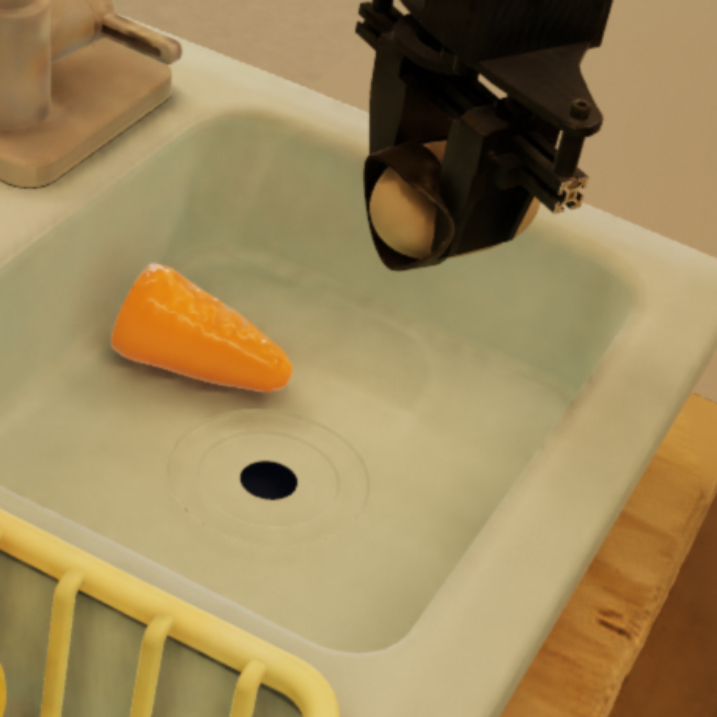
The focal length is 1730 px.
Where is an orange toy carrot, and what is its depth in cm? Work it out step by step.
Pixel: (247, 357)
Edges: (124, 300), (287, 382)
Size in the image = sqrt((287 - 124)^2 + (382 - 300)^2) = 182 px
True size ≈ 5.9 cm
Depth = focal length * true size / size in the image = 1730 * 5.9 / 182 = 56.1 cm
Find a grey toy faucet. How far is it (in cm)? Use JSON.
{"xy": [8, 2], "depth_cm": 53.3}
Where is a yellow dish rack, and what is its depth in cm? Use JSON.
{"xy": [7, 532], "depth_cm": 42.2}
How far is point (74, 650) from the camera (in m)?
0.43
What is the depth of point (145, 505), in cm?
52.7
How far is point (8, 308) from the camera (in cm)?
52.7
